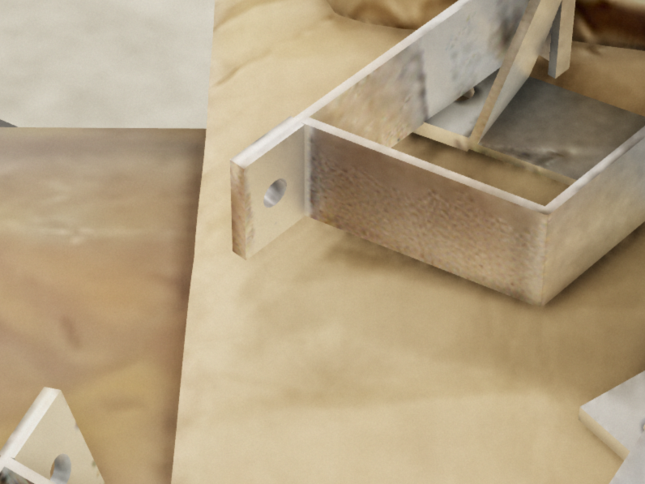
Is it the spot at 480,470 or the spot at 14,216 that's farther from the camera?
spot at 14,216
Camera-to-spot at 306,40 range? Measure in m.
0.433
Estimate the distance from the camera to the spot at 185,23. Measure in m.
1.760
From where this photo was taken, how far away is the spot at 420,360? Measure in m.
0.376
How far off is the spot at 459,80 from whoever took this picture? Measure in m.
0.409
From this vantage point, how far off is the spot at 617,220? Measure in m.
0.386
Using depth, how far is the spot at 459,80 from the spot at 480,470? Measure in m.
0.073
